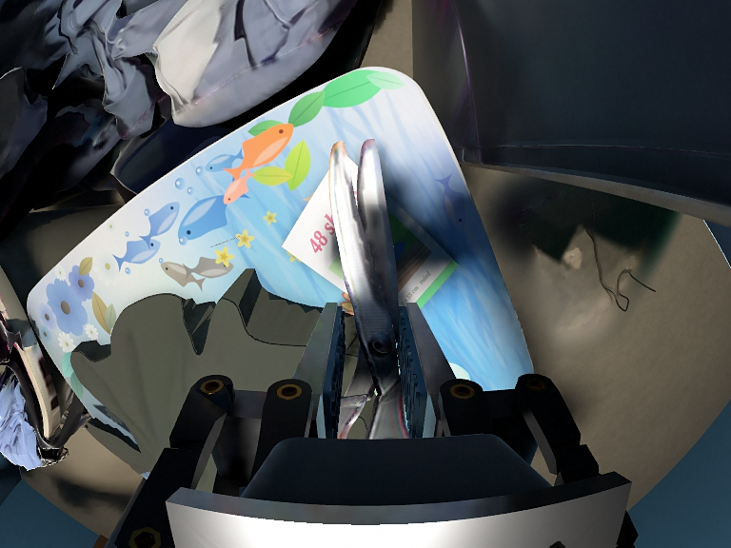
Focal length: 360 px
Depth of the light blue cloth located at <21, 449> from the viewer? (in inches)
Approximately 15.3in.
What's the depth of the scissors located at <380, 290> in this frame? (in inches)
Its depth is about 5.6in.
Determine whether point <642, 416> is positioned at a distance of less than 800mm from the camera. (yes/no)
no
